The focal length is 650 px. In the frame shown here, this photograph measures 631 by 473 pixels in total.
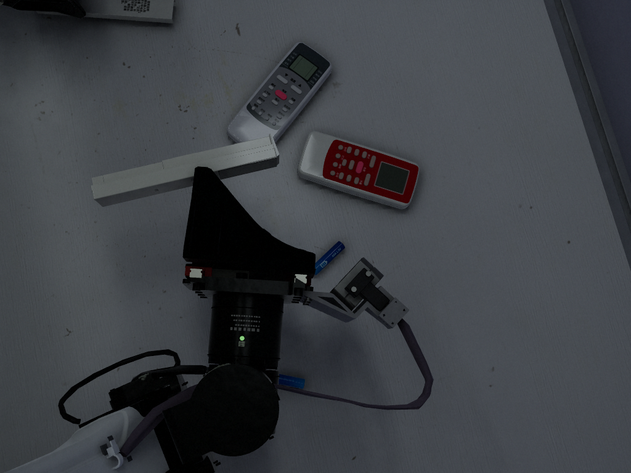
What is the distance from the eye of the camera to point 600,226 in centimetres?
72.0

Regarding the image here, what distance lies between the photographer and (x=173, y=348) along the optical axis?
66.5 centimetres

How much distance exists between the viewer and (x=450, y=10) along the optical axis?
2.480 ft

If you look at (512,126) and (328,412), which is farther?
(512,126)

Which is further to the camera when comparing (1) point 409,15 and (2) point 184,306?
(1) point 409,15

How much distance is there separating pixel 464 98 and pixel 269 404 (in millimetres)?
461

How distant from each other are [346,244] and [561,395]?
0.905 feet

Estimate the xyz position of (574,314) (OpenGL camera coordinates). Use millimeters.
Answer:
(278, -84, -700)

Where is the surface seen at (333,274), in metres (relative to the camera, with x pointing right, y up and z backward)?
(0.019, -0.040, -0.690)

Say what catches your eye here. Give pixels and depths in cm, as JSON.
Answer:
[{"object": "slim white remote control", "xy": [126, 190], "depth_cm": 51.9}, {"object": "blue battery", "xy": [331, 255], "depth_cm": 68.4}]

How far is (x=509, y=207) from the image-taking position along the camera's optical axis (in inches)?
28.23

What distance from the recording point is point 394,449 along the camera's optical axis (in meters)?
0.662

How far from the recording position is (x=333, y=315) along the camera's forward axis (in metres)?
0.547

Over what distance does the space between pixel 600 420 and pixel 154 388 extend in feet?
1.534

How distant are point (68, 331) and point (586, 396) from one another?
0.540 m

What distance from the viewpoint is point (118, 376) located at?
25.85 inches

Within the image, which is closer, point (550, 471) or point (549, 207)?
point (550, 471)

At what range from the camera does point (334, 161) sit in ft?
2.271
